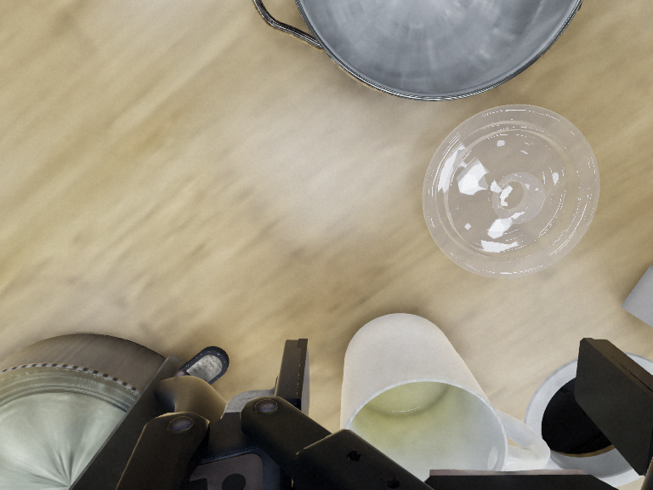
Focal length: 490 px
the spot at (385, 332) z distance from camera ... 25cm.
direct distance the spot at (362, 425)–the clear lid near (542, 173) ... 16cm.
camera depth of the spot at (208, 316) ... 28cm.
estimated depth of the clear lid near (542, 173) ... 25cm.
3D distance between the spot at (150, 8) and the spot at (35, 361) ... 19cm.
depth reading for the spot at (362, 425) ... 27cm.
